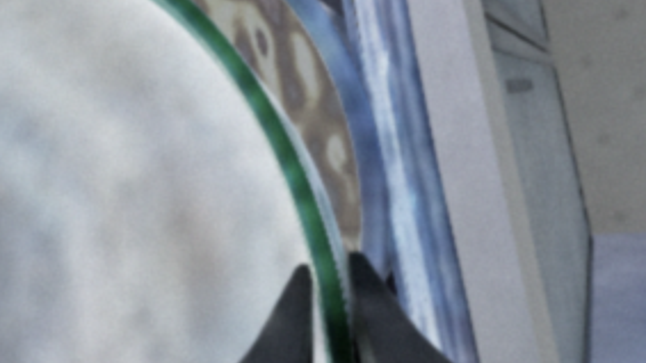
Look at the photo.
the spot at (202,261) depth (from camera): 19.1 centimetres
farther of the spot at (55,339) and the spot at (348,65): the spot at (348,65)
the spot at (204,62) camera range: 13.9 centimetres
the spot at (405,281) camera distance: 25.3 centimetres
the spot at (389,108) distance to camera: 24.0 centimetres
